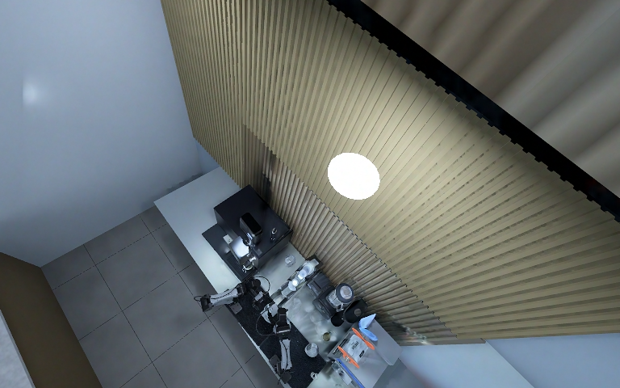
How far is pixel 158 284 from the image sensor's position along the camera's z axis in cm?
297.9

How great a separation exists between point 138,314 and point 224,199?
1.512 meters

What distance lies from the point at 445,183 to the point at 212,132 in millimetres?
2043

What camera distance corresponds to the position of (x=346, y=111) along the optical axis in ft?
3.821

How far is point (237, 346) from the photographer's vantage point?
9.334 feet

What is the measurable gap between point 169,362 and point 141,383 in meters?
0.266

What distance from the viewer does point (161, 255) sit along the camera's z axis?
123.24 inches

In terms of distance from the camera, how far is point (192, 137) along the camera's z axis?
2955 mm

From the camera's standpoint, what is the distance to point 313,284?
229.2 centimetres

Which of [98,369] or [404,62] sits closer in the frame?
[404,62]

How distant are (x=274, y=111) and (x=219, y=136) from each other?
1000 mm

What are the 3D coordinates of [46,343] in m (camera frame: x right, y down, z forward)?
(-2.089, 1.180, 2.180)

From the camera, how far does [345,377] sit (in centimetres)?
197.9

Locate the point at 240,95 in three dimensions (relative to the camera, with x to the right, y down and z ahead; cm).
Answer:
(-43.0, -61.1, 171.2)

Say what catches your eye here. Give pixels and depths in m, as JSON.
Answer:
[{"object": "dark grey receipt printer", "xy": [323, 284], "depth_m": 2.304}, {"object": "black blender", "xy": [322, 308], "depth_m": 2.180}, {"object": "black espresso machine", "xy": [266, 216], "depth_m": 2.265}, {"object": "espresso machine drip tray", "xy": [216, 241], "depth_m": 2.391}]

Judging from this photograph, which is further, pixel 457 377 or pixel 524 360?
pixel 457 377

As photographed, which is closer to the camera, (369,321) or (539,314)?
(539,314)

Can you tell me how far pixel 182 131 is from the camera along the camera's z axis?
279.2 centimetres
